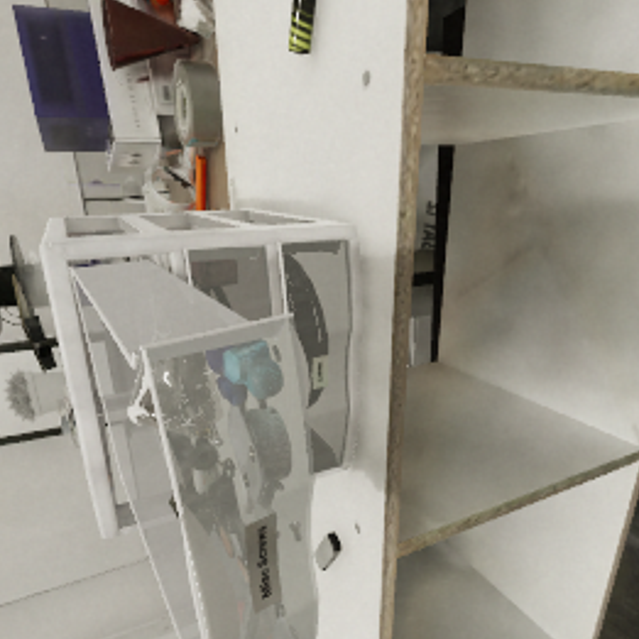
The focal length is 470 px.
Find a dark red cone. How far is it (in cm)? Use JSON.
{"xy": [133, 33], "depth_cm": 66.1}
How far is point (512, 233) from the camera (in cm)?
54.1
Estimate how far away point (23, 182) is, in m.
1.09
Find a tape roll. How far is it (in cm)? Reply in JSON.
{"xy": [194, 126], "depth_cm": 68.6}
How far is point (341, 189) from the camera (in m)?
0.30
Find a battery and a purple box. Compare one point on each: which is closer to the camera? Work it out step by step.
Battery: at (297, 35), depth: about 28.8 cm
Purple box: at (45, 40), depth: about 70.6 cm
Comparison: 28.8 < 70.6
Closer to the camera: battery
